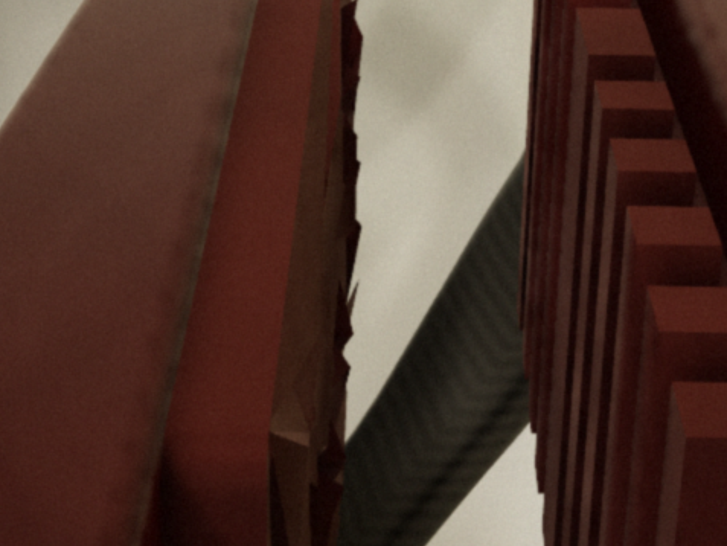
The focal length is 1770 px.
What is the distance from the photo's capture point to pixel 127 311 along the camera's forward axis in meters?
0.04

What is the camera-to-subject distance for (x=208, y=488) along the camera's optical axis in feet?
0.11

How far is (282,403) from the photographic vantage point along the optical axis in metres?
0.04

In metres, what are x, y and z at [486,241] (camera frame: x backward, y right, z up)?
(-0.155, 0.011, 0.003)

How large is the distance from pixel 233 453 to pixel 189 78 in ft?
0.05

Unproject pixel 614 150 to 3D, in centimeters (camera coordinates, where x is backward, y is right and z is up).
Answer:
(-4.6, 0.7, 0.3)

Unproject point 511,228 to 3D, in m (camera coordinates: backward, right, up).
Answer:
(-0.152, 0.013, 0.004)

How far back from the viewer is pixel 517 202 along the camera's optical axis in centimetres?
15.0

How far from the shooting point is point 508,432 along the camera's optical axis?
16.4 cm

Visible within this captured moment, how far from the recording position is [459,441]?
0.535 feet

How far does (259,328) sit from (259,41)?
1.6 cm

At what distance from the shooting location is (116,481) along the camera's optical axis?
0.03 m

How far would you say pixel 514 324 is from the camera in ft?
0.52

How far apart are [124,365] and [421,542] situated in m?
0.13

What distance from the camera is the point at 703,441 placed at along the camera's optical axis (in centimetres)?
3.4
